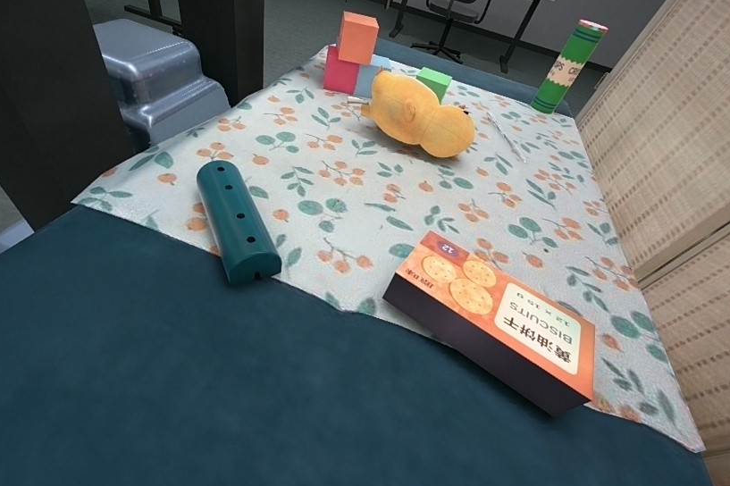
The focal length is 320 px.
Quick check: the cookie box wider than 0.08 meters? Yes.
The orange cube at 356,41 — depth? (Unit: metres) 0.65 meters.
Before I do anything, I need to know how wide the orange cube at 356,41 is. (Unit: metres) 0.07 meters.
